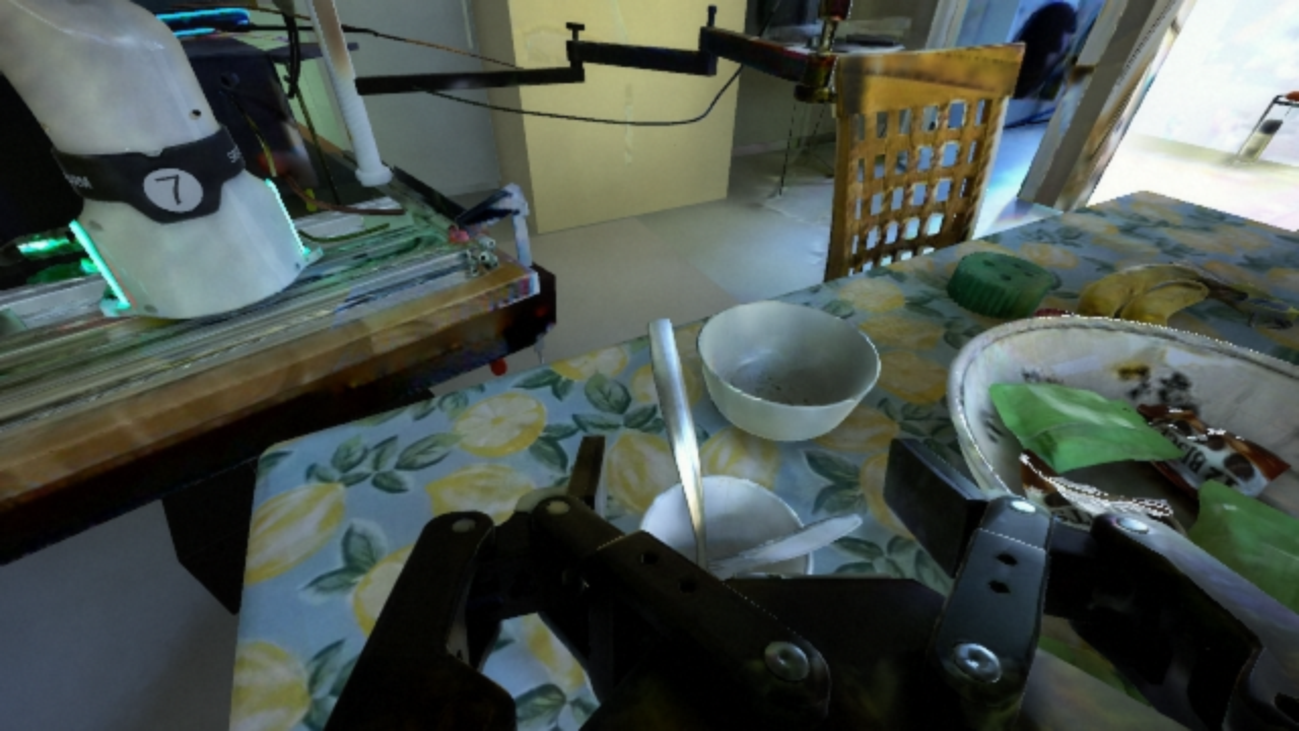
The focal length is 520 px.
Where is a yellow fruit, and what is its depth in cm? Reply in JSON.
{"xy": [1161, 289], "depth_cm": 56.5}
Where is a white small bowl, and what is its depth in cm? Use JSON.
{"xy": [745, 368], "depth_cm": 49.3}
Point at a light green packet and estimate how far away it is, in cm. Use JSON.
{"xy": [1036, 407], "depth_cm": 40.6}
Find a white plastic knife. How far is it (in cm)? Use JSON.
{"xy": [833, 528], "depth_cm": 22.0}
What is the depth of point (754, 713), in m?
0.07
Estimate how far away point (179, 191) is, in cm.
43.1
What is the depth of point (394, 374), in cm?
59.9
